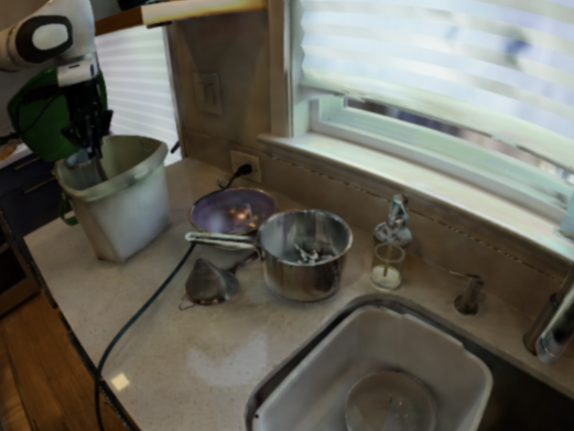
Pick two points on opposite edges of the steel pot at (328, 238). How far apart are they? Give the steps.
Physical size ≈ 29.4 cm
Opposite edges: (185, 235), (346, 262)
Apparent size = √((346 - 185)² + (262 - 235)²) = 163 px
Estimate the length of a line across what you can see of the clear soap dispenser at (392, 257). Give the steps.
Physical size ≈ 6.3 cm
Opposite edges: (372, 253), (405, 260)
Apparent size = √((405 - 372)² + (260 - 253)²) = 34 px
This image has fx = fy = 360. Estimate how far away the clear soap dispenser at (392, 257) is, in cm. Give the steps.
Distance = focal length × physical size / apparent size = 360 × 6.3 / 34 = 66.7 cm
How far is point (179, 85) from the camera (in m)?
1.070
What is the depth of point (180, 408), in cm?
50.5
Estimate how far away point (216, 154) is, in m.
1.096
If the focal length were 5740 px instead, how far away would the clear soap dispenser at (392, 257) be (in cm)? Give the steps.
Distance = focal length × physical size / apparent size = 5740 × 6.3 / 34 = 1063.6 cm
